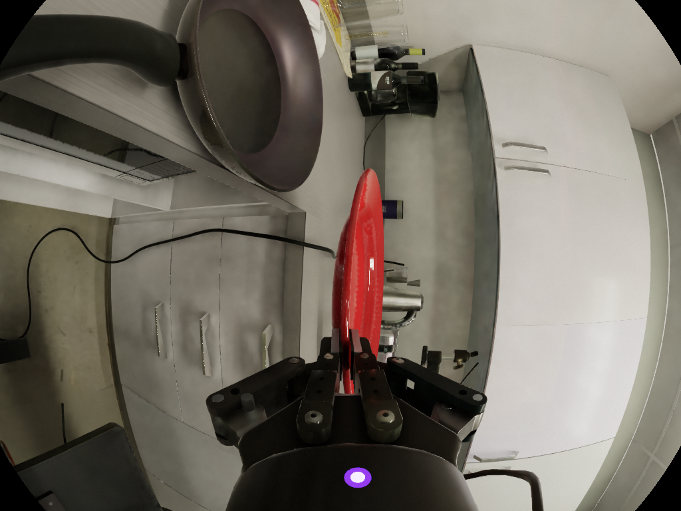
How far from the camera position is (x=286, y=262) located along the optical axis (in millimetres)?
533

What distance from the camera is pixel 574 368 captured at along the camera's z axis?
0.613 meters

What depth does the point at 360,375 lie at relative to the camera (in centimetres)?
11.5

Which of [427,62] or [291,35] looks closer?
[291,35]

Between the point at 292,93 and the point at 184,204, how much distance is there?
16.60 inches

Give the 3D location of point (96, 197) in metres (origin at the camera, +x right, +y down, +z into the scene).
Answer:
(-0.852, -0.203, 0.647)

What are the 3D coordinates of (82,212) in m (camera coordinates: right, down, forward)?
(-0.866, -0.144, 0.599)

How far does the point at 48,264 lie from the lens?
53.9 centimetres

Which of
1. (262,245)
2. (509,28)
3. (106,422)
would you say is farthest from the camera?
(106,422)

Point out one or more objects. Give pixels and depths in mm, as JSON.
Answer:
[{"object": "silver container", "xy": [402, 296], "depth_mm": 878}, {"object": "dark frying pan", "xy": [274, 80], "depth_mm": 345}, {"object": "dark wine bottle", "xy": [386, 78], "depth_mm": 781}, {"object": "drawer", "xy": [141, 371], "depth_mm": 689}]

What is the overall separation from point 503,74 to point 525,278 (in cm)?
74.5

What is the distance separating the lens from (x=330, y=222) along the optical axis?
70.0 cm

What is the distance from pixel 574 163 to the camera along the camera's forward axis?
644 millimetres

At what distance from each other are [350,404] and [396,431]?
2.8 centimetres

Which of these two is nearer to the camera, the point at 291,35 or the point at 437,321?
the point at 291,35

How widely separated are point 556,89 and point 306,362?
1.262 metres

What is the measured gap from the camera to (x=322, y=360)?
13.8 centimetres

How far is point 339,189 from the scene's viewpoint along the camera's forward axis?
772 mm
